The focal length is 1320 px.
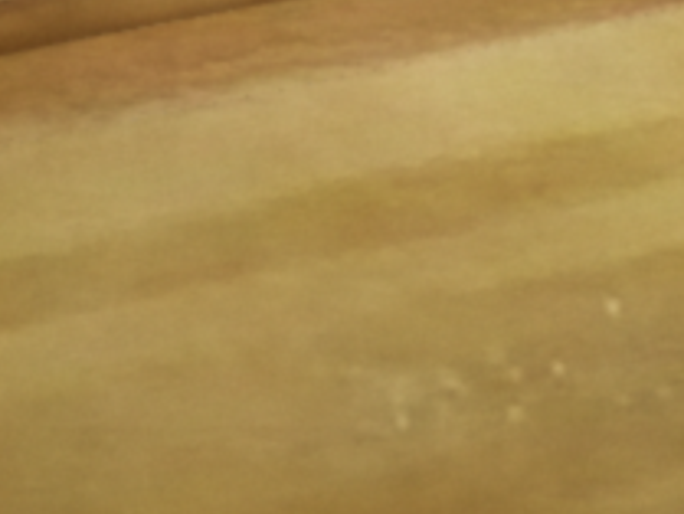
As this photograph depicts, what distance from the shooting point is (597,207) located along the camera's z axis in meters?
0.237

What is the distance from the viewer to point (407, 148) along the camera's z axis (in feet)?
0.805

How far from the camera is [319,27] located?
26.5 cm

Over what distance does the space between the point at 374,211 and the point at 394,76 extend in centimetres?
2.9

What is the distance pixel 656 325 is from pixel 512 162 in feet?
0.135

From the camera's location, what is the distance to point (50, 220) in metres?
0.245

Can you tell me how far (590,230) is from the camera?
0.770ft

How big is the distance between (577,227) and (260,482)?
72mm

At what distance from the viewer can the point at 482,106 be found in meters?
0.248

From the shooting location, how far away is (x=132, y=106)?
0.258 meters

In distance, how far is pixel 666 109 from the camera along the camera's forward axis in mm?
244

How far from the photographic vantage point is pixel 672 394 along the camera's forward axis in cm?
22.0

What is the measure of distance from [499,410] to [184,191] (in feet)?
0.232

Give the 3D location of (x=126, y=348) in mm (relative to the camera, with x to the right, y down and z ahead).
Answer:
(-37, 16, 233)

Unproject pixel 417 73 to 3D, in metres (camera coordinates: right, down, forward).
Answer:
(0.014, -0.035, 0.252)

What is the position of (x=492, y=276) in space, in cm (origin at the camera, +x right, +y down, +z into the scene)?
(2.7, 0.3, 23.3)
